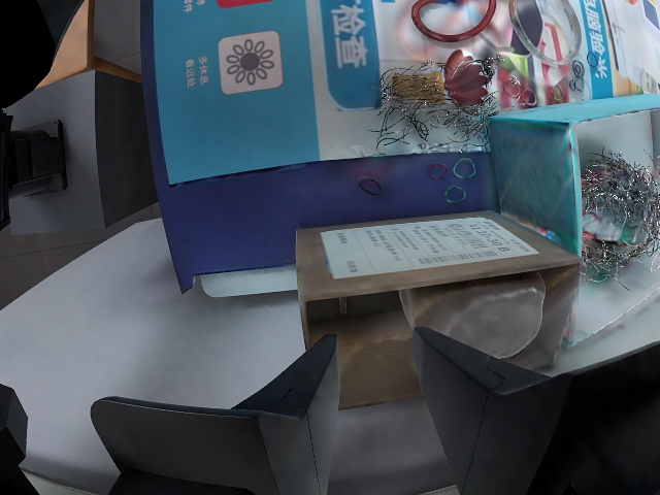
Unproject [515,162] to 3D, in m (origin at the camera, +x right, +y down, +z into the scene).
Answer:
(0.140, -0.064, 0.215)

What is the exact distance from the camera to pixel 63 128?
8.22 inches

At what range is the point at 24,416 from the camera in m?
0.03

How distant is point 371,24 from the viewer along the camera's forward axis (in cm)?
20.8

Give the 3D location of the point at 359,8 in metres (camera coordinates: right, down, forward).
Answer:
(0.022, -0.183, 0.204)

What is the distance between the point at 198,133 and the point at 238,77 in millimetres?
52

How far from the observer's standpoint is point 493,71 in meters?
0.22

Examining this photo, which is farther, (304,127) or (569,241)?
(304,127)

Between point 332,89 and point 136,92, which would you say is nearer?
point 332,89

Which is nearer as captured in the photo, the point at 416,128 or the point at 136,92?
the point at 416,128

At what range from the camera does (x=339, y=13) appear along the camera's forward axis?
205 millimetres

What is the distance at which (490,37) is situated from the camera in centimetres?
21.5

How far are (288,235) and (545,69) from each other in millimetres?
281

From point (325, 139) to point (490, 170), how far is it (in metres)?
0.14

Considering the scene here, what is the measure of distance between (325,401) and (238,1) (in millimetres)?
265

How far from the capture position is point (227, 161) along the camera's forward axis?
236mm

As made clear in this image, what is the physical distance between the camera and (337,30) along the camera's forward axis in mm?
209
